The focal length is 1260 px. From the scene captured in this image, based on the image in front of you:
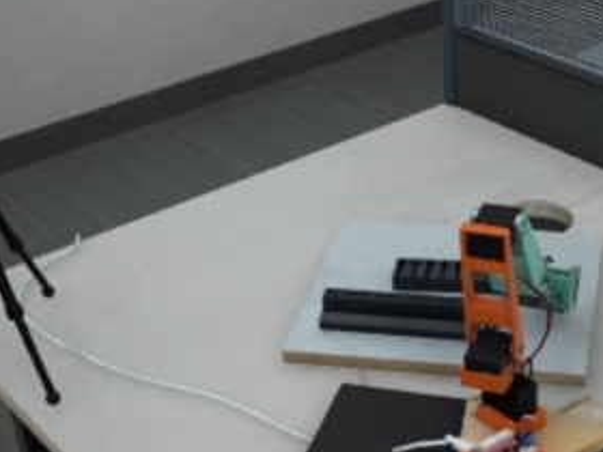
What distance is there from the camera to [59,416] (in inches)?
46.11

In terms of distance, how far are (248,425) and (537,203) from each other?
502 millimetres

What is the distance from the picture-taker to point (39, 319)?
1323mm

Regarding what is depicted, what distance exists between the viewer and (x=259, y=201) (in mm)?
1518

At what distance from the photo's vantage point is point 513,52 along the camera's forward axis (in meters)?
1.579

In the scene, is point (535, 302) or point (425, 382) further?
point (425, 382)

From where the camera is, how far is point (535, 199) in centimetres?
146.7

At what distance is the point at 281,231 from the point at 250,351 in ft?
0.796

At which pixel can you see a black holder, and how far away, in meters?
(414, 267), 1.307 meters

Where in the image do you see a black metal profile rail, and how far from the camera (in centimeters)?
(401, 321), 121.0 centimeters

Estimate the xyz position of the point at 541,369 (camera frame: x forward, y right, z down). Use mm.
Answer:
(1146, 221, 132)

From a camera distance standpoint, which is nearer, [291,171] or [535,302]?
[535,302]

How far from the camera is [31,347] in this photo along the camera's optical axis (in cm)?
117.3

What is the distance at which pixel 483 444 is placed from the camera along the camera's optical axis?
100.6 cm

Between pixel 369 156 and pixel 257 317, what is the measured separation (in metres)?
0.384

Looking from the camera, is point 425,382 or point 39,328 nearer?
point 425,382

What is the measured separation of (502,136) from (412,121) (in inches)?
5.13

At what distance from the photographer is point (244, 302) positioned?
51.95 inches

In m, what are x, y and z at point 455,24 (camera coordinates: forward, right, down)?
(1.658, 0.202, -0.264)
